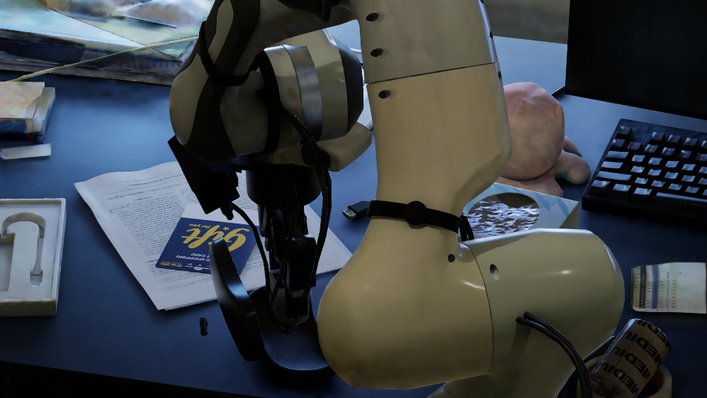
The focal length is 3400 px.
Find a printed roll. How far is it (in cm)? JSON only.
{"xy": [645, 347], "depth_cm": 334.8}
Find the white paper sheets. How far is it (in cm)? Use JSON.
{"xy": [139, 211], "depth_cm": 368.5}
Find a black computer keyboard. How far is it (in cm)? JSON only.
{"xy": [676, 160], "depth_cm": 371.6}
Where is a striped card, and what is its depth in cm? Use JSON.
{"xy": [681, 296], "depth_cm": 353.0}
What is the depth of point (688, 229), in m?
3.660
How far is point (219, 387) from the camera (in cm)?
339.5
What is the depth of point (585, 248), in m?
2.773
